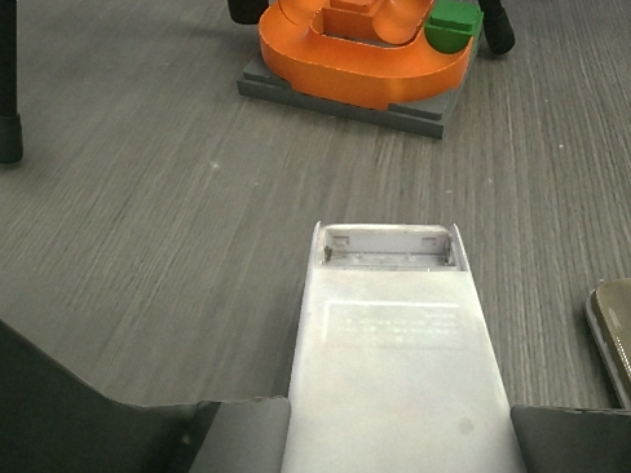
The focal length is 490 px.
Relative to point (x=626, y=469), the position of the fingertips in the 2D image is higher.
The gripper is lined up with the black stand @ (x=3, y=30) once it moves 6.8 inches left and 2.6 inches up.
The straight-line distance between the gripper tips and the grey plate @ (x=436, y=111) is 7.9 inches.
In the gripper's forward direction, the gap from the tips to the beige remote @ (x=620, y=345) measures 2.5 inches.
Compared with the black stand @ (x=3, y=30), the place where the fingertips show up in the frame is lower.
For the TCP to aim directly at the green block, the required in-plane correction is 1.9 inches right and 2.5 inches up.
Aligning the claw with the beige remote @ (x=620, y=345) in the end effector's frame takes 3.5 inches right and 1.4 inches down.
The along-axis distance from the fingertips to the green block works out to 9.7 inches.
